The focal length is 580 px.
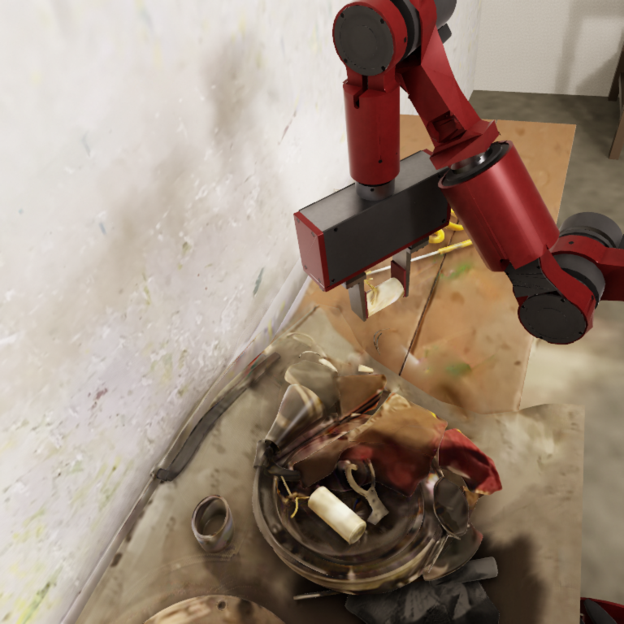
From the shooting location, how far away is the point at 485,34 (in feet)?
7.178

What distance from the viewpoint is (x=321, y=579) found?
56.7cm

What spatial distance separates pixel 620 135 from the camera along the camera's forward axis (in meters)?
1.868

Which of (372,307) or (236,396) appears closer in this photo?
(372,307)

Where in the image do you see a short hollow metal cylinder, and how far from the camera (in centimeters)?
[210,517], 67.3 centimeters

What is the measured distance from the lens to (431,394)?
30.26 inches

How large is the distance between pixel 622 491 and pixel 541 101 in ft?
5.282

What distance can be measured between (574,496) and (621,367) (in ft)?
2.708

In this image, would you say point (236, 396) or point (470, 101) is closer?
point (236, 396)

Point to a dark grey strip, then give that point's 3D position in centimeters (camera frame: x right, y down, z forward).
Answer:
(200, 432), at (-14.6, 15.7, 75.5)

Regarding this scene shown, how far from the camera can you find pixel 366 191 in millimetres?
534

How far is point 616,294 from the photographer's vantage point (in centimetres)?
57.6

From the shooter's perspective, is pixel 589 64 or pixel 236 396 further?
pixel 589 64

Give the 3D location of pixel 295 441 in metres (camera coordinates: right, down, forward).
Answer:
(-0.020, 0.154, 0.691)

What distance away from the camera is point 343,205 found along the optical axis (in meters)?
0.540

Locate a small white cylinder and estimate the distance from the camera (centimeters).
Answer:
(381, 296), 64.5 centimeters

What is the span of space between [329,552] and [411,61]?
1.603ft

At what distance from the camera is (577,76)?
2192mm

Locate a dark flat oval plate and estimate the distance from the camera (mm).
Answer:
(456, 509), 602 mm

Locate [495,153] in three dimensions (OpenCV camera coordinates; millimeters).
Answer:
(155, -134, 490)

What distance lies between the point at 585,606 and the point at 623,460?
429mm
